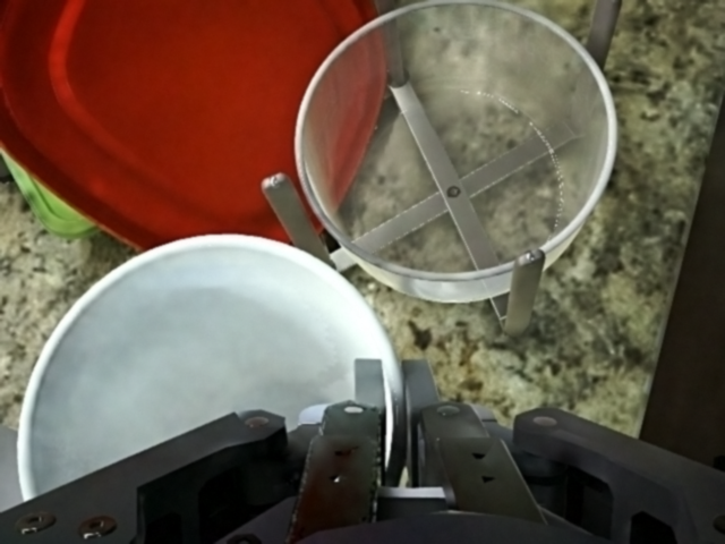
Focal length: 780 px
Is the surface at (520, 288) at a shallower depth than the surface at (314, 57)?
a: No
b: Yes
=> b: Yes
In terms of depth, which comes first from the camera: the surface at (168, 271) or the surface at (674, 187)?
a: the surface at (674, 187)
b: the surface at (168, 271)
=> b: the surface at (168, 271)
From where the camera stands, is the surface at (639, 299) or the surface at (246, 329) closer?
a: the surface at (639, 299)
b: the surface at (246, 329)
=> b: the surface at (246, 329)
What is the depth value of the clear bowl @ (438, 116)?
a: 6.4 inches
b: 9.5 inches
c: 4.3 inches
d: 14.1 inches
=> d: 14.1 inches
